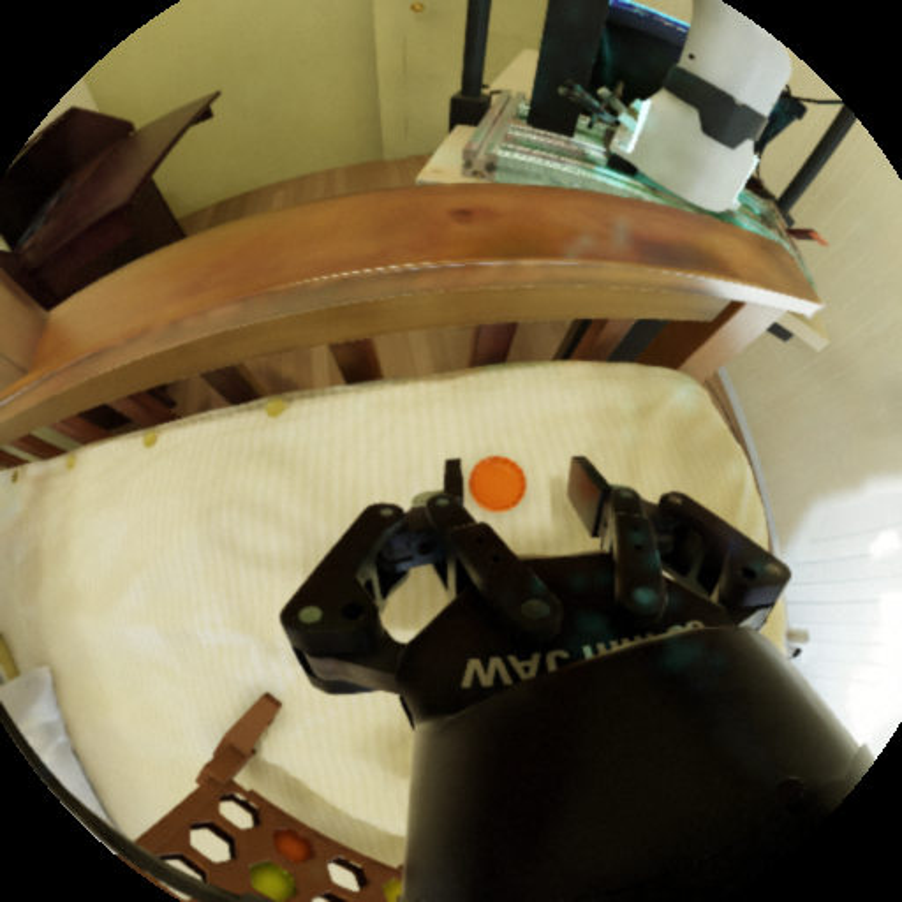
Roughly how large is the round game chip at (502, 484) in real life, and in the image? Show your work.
Real span ≈ 3.2 cm
Edges: (468, 484), (526, 484)
Span in the image = 526 - 468 = 58 px
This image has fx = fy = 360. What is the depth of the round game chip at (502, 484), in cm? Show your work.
Distance = focal length × real span / span in the image = 360 × 3.2 / 58 = 19.9 cm
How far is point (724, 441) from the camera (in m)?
0.224
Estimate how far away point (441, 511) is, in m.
0.112
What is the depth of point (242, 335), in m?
0.173
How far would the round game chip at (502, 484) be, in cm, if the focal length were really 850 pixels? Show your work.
Distance = focal length × real span / span in the image = 850 × 3.2 / 58 = 46.9 cm
